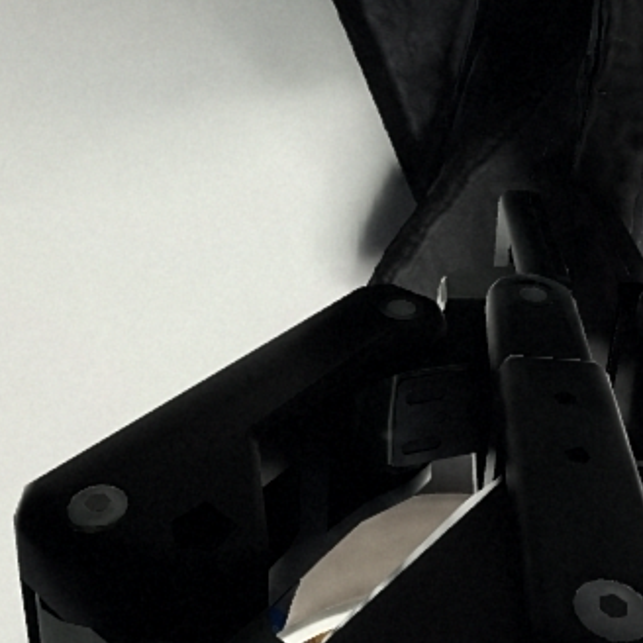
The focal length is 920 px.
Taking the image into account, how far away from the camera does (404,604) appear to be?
8.2 cm

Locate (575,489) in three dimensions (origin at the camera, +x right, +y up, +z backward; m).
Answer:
(0.023, -0.015, -0.083)

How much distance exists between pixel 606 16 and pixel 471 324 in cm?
7.0

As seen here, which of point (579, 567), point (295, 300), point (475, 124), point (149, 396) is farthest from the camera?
point (149, 396)

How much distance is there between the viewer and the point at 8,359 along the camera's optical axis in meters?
0.319

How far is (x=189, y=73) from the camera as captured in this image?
0.774ft

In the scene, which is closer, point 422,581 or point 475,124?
point 422,581

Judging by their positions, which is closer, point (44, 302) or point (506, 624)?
point (506, 624)

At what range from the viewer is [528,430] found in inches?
3.57

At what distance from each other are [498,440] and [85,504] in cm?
4.3

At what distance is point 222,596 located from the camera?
8.2 centimetres

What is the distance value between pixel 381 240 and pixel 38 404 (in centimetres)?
14.2

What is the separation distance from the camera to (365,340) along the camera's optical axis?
0.368 ft

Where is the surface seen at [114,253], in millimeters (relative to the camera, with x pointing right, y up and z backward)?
(-63, 21, -283)

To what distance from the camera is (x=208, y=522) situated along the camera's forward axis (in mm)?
89

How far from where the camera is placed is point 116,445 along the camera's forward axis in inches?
3.73

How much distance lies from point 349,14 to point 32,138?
96 millimetres

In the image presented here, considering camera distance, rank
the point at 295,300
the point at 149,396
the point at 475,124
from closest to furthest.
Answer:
the point at 475,124 → the point at 295,300 → the point at 149,396

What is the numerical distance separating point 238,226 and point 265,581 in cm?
19.4

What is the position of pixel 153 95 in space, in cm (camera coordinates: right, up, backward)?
(-4.5, 6.0, -24.1)

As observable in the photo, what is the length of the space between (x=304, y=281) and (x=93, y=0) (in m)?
0.106

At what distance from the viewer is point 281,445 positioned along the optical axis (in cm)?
10.2

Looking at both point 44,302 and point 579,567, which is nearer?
point 579,567
